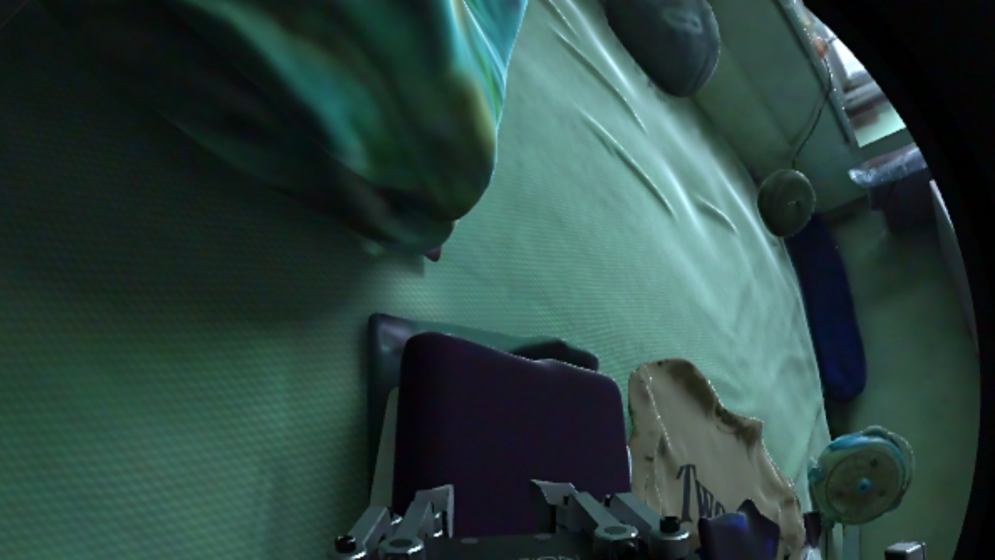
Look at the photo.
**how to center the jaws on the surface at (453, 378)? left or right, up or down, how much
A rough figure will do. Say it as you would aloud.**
left two centimetres / up five centimetres

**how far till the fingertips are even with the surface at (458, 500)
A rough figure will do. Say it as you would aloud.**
five centimetres

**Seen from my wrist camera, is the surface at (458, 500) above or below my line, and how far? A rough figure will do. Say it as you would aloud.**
down two centimetres

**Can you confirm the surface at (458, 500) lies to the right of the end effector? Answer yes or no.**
no

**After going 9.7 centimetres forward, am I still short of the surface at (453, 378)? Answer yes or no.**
no

